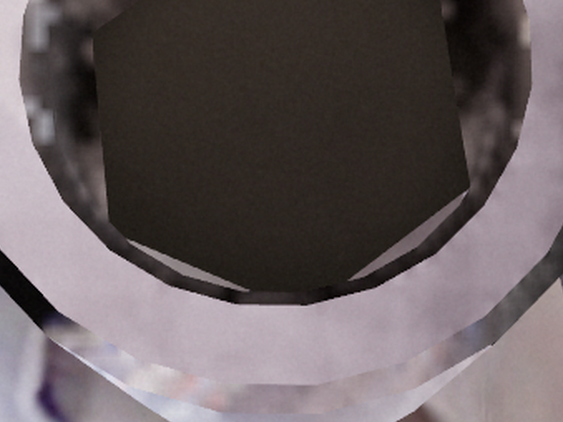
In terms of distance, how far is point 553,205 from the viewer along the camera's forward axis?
0.049m

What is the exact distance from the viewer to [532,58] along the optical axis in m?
0.050

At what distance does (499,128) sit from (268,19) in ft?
0.041

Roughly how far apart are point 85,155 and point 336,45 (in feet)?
0.040

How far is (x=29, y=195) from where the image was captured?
0.049 m

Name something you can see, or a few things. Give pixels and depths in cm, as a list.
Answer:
- metal socket [377,166]: 5.7 cm

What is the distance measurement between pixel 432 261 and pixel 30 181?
0.014 metres

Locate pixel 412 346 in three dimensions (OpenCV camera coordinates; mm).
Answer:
(5, 5, 48)

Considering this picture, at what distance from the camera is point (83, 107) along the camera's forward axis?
2.38 inches

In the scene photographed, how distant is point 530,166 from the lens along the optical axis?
49 mm

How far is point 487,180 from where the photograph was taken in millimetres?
50

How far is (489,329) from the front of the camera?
0.160 ft

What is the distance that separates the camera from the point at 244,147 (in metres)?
0.058

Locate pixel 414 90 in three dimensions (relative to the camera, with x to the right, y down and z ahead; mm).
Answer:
(6, -5, 58)
